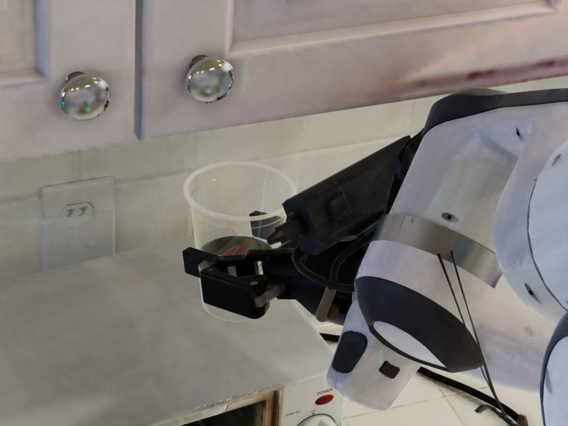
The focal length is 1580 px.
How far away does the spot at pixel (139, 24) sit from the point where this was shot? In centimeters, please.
Around 102.1cm.
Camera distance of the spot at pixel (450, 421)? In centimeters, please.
Depth: 156.0cm.
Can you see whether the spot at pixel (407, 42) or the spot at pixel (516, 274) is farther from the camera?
The spot at pixel (407, 42) lies farther out.
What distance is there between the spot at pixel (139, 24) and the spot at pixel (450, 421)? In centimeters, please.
68.1cm
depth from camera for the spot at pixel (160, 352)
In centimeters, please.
Somewhere near 131.2cm.
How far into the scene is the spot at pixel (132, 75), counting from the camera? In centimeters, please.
Estimated at 103.5cm.
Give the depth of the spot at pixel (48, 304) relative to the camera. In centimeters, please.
Looks like 135.3cm.
